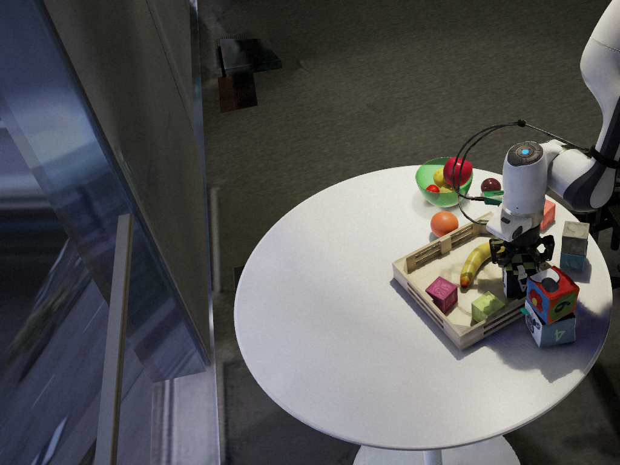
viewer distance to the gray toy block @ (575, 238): 1.6 m
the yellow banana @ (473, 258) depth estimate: 1.7 m
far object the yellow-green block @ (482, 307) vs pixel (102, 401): Pixel (102, 401)
